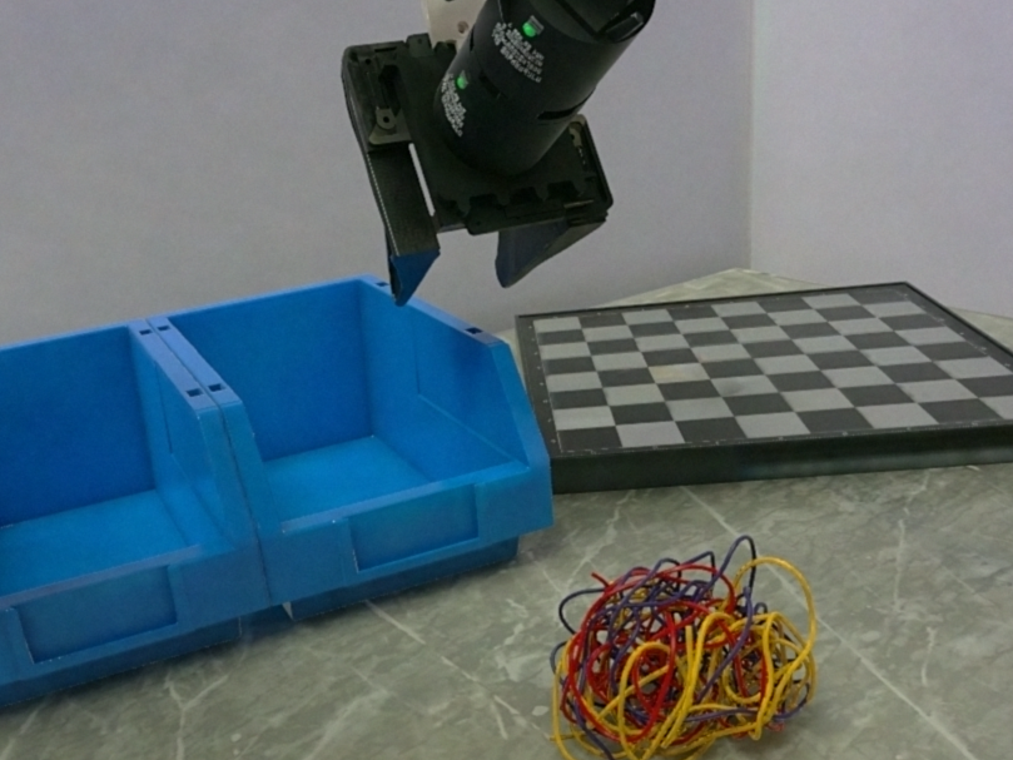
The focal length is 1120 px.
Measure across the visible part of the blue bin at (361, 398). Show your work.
True span ~ 15.1 cm
Edge pixels: (235, 464), (521, 380)
Apparent span = sqrt((521 - 235)**2 + (464 - 380)**2) = 298 px
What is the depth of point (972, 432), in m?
0.624
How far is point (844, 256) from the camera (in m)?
1.055
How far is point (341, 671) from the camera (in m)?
0.509
